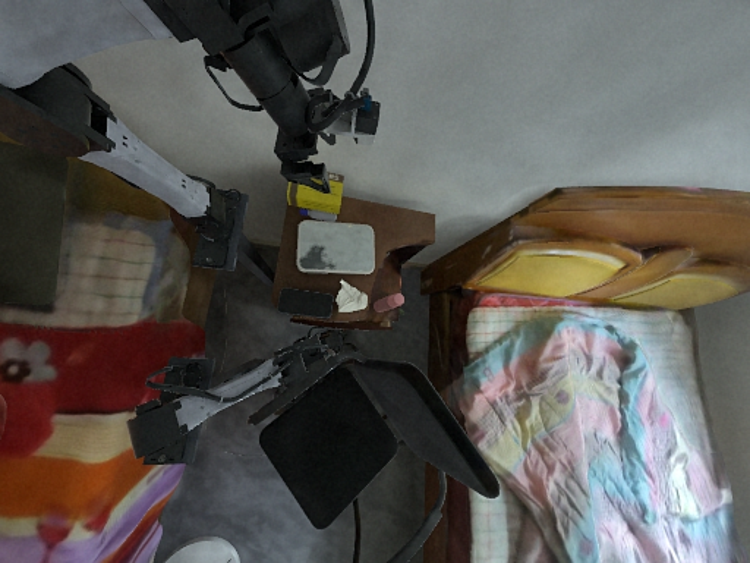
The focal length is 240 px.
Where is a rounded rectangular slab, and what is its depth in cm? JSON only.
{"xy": [336, 255], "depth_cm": 69.4}
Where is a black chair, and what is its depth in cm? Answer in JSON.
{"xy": [334, 431], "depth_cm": 92.0}
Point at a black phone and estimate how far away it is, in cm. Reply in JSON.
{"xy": [311, 307], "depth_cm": 65.6}
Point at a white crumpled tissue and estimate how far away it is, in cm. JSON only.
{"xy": [344, 301], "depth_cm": 68.6}
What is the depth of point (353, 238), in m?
0.718
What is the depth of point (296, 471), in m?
0.853
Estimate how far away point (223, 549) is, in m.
1.083
